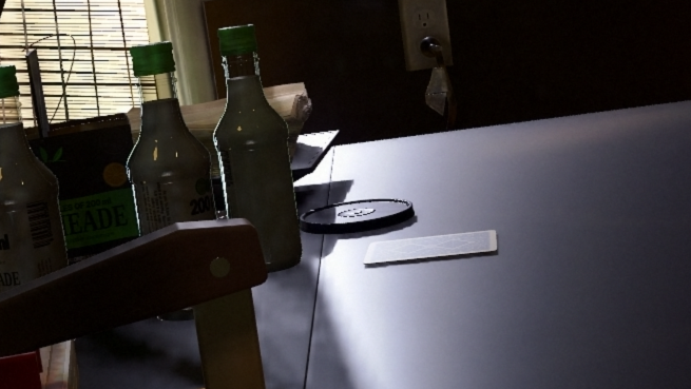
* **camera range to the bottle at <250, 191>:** 84.7 centimeters
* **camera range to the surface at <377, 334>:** 68.8 centimeters
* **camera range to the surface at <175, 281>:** 37.1 centimeters
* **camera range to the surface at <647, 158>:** 110.7 centimeters
